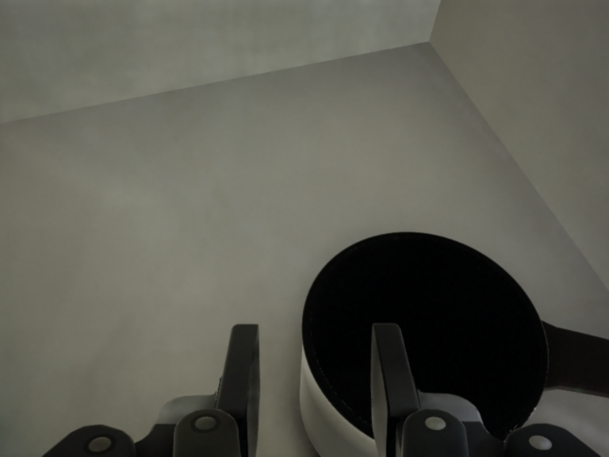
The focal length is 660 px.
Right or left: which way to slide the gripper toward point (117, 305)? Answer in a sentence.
For alignment with point (117, 305), the direction of travel is left.
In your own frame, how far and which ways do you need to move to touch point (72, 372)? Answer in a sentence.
The fingertips will meet point (72, 372) after a gripper-frame move of 9.2 cm left, 5.0 cm down and 6.8 cm forward.
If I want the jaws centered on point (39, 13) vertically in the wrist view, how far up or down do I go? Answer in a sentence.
For the arm to point straight at point (39, 13), its up/down shift in the gripper's own frame is 7.6 cm up.
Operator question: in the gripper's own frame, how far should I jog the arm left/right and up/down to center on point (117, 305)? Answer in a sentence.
The in-plane displacement from the gripper axis to point (117, 305) amounts to 8.0 cm left and 3.5 cm down.
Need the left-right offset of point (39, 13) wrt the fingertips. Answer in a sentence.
Measured left/right from the fingertips, point (39, 13) sits 11.8 cm left.
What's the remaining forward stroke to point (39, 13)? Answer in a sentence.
Looking down the gripper's axis, the fingertips are behind point (39, 13) by 15.2 cm.
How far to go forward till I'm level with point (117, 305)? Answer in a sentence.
The remaining forward travel before the fingers are even with point (117, 305) is 9.3 cm.
